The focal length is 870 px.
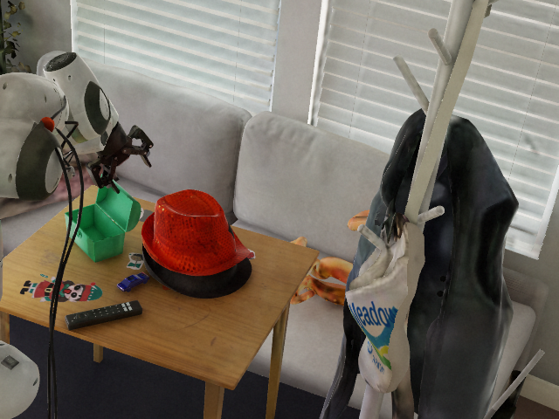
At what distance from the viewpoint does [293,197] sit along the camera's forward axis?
2.887m

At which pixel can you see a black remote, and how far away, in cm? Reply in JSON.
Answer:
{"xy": [94, 315], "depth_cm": 170.6}

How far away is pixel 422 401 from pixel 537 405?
55.81 inches

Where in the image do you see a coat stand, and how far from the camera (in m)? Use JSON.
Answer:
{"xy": [431, 108], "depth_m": 1.484}

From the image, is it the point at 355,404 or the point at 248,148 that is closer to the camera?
the point at 355,404

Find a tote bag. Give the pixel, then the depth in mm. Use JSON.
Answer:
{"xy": [373, 300], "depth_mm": 1608}

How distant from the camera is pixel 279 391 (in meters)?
2.328

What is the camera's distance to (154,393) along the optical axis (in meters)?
2.276

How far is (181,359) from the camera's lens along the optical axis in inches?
64.78

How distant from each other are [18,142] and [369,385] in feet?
2.965

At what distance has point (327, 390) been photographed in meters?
2.395

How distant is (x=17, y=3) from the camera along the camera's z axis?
3455mm

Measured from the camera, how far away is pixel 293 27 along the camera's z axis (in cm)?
288.0

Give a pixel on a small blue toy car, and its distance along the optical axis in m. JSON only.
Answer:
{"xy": [137, 278], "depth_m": 1.819}

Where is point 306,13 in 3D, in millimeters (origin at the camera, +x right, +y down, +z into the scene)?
(87, -637, 2835)

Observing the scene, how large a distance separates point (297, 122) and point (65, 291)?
1.297 m

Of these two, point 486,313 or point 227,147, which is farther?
point 227,147

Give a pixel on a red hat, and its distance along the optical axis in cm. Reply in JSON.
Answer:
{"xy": [167, 233], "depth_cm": 182.0}

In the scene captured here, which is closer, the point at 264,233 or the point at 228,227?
the point at 228,227

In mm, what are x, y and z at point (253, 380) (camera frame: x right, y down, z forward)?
(-70, 461, 2355)

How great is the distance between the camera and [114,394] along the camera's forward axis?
2260 mm

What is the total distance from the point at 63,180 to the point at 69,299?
134.6 centimetres
